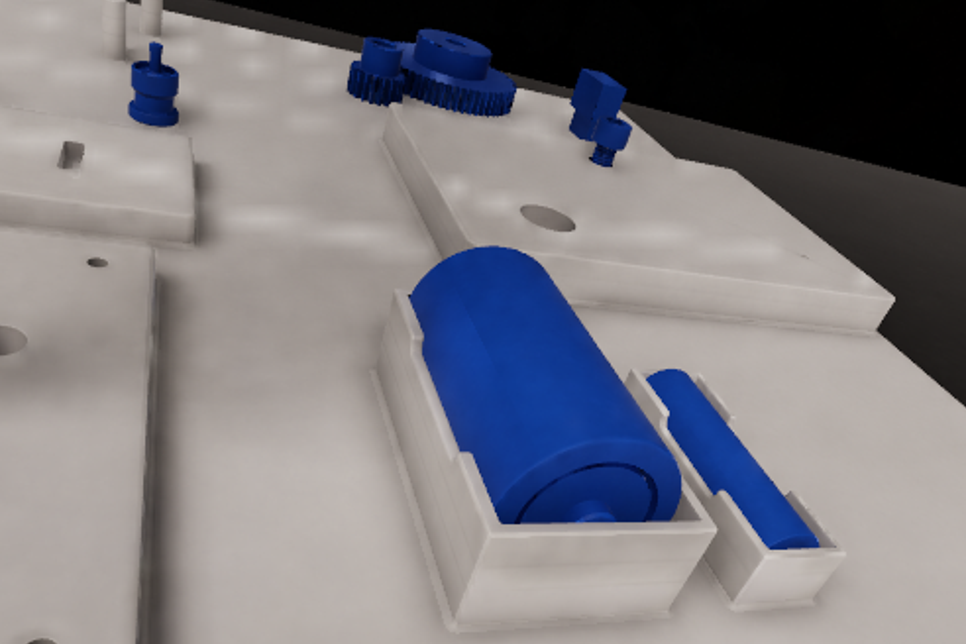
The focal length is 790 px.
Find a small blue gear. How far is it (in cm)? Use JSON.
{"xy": [379, 85], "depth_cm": 30.8}
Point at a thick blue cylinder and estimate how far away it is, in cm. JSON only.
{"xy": [493, 348], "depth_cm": 12.9}
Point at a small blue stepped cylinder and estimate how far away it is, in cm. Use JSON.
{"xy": [154, 87], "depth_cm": 22.9}
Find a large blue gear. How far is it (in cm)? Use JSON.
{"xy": [450, 77], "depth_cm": 33.7}
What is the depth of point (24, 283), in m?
0.143
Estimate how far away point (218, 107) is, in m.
0.263
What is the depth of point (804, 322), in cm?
25.0
